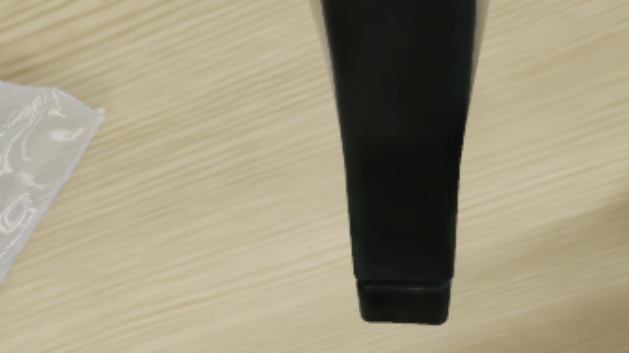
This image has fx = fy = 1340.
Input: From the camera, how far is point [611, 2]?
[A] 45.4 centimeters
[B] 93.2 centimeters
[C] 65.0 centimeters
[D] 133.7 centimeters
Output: A
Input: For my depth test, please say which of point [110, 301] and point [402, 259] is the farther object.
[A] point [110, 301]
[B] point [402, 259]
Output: A
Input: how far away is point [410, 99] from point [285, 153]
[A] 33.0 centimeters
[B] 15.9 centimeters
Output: A
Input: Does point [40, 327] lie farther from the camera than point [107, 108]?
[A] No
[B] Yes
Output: B
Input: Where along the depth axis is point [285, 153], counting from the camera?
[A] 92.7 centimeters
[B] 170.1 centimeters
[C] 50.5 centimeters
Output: C
